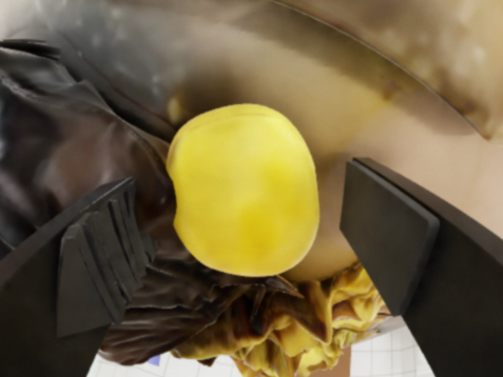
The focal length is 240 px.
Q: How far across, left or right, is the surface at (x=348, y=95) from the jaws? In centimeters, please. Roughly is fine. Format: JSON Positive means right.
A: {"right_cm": 3}
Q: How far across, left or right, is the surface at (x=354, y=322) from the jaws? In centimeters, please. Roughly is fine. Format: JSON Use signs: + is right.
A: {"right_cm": 10}
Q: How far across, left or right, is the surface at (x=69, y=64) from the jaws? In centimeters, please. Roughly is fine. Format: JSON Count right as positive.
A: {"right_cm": -9}
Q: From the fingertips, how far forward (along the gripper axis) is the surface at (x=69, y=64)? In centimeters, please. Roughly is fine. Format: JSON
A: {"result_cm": 2}
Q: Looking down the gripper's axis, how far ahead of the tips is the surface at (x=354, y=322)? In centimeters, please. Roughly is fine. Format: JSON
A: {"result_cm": 5}
